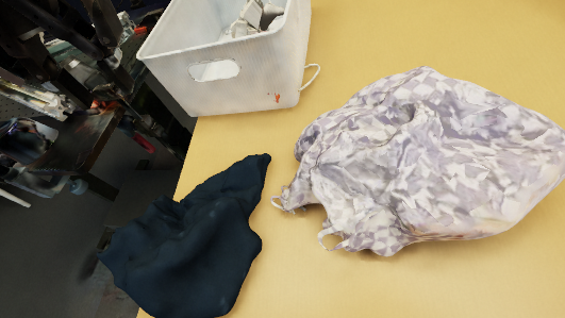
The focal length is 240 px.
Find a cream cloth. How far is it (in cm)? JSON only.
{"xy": [255, 19], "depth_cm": 51.5}
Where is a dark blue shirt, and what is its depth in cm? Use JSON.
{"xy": [197, 258], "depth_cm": 31.8}
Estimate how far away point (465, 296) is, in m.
0.276
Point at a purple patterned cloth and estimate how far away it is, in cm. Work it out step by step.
Pixel: (442, 170)
Edges: (390, 256), (469, 82)
Span in the image = √((469 - 390)² + (256 - 82)²) = 191 px
Physical span ≈ 21.6 cm
Depth = focal length · physical span / span in the image = 240 · 21.6 / 191 = 27.1 cm
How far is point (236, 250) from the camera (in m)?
0.344
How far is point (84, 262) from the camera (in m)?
1.394
